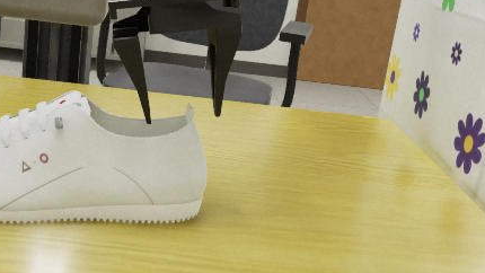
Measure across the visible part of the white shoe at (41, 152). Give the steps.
Real span ≈ 9.7 cm
Opposite edges: (41, 101), (41, 219)
Span in the image = 219 - 101 = 118 px
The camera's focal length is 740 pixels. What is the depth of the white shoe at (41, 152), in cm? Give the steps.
Depth = focal length · real span / span in the image = 740 · 9.7 / 118 = 60.8 cm
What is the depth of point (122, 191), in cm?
59.1
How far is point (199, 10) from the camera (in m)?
0.57
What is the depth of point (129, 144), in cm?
59.7
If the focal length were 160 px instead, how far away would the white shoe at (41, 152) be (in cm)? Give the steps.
Depth = focal length · real span / span in the image = 160 · 9.7 / 118 = 13.2 cm
